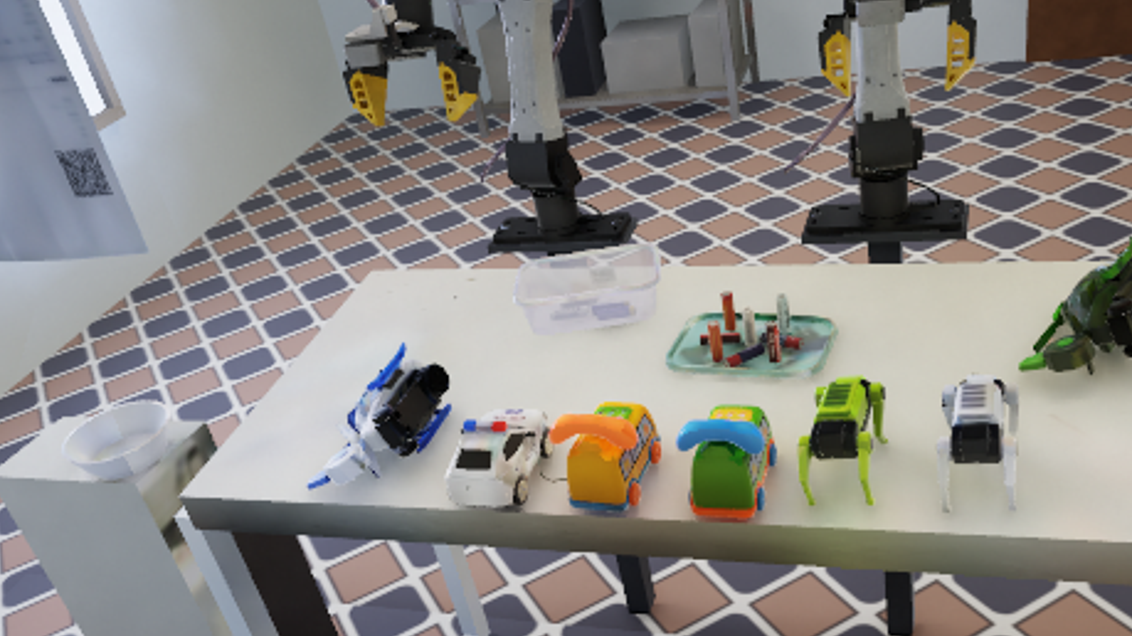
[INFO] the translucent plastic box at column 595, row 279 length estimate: 0.180 metres.
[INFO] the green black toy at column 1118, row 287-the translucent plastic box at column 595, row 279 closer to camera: The green black toy.
